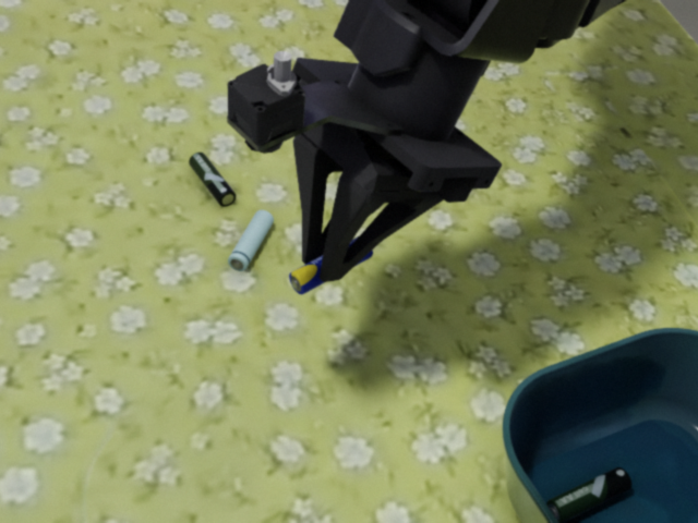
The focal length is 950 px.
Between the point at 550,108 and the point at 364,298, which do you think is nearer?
the point at 364,298

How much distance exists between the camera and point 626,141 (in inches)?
30.17

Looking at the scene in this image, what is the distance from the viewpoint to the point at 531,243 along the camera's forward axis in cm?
67.8

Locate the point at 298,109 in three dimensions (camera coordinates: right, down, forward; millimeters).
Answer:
(-22, -65, 409)

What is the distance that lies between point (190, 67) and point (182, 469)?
38.1cm

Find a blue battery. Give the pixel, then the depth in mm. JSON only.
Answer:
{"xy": [305, 282], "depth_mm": 513}

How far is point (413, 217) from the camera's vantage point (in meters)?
0.507

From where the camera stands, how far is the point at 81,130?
725 millimetres

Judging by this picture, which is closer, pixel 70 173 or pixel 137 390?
pixel 137 390

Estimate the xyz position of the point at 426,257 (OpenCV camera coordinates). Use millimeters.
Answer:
(54, -3, 660)

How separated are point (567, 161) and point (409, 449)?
29.8cm

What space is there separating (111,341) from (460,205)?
27.0cm

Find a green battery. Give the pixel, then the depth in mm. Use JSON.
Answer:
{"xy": [611, 479], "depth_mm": 530}

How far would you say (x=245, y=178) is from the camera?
70.2cm

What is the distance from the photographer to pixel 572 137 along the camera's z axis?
2.506ft

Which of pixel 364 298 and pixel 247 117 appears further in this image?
pixel 364 298

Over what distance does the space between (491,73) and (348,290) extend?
28.4 centimetres

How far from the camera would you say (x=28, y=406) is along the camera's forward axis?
549mm

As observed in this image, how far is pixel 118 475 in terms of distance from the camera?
524mm
